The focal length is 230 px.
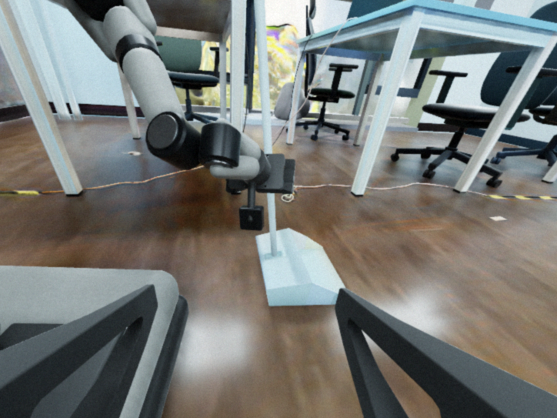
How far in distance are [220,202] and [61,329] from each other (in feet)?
3.35

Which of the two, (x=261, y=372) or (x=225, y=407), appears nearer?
(x=225, y=407)

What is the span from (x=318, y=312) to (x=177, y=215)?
0.66 meters

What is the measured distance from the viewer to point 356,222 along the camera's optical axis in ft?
3.37

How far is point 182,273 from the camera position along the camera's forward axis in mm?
631

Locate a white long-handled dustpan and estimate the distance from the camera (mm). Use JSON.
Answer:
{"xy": [282, 251], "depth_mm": 644}

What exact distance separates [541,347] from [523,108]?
143.4 cm

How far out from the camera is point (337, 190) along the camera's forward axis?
1343 millimetres

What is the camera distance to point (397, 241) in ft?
3.05

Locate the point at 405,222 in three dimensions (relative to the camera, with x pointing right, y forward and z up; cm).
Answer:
(56.2, 108.0, -8.3)

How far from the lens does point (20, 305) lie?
0.29 metres

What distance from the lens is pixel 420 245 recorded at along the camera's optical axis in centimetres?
92.5

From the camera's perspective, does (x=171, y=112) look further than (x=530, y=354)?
No

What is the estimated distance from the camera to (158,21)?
4.902 ft

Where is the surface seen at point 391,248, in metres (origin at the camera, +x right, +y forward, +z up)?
(0.416, 0.882, -0.163)

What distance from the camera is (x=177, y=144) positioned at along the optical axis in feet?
0.95

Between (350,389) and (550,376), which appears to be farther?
(550,376)

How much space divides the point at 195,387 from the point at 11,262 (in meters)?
0.68
